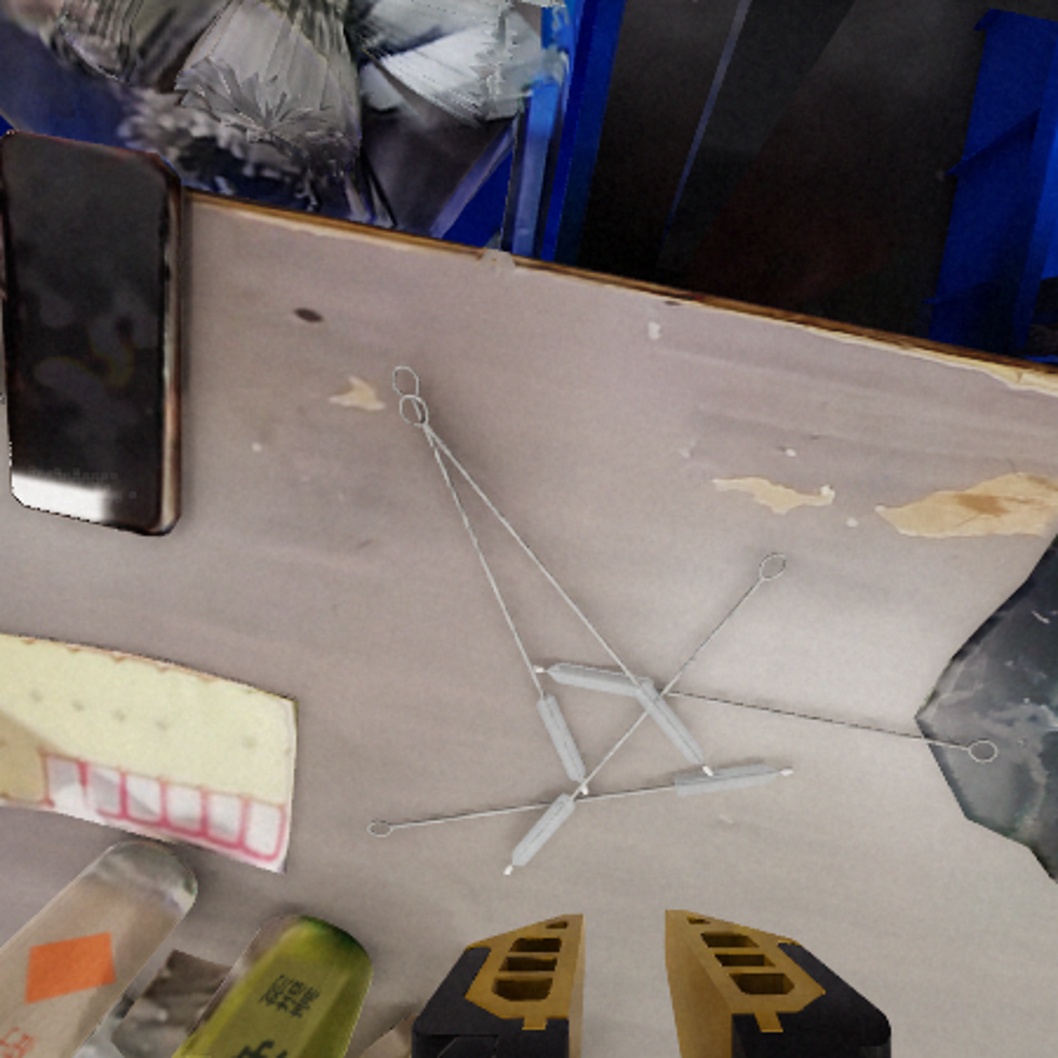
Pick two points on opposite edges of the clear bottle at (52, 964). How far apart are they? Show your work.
Physical span ≈ 6.2 cm
Edge pixels: (14, 934), (110, 1010)
Span in the image = √((110 - 14)² + (1010 - 934)²) = 122 px
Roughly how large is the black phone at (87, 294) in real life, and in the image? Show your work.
Physical span ≈ 16.3 cm
Edge pixels: (86, 141), (90, 524)
Span in the image = √((90 - 86)² + (524 - 141)²) = 383 px
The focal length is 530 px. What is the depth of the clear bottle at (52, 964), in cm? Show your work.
Depth = focal length × physical span / span in the image = 530 × 6.2 / 122 = 26.9 cm
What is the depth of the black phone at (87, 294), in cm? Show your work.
Depth = focal length × physical span / span in the image = 530 × 16.3 / 383 = 22.6 cm
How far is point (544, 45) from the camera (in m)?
0.326
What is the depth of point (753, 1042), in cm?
8.2
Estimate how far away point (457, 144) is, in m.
0.342
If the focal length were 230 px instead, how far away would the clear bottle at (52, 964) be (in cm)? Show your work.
Depth = focal length × physical span / span in the image = 230 × 6.2 / 122 = 11.7 cm
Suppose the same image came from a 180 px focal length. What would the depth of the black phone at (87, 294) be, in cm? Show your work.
Depth = focal length × physical span / span in the image = 180 × 16.3 / 383 = 7.7 cm
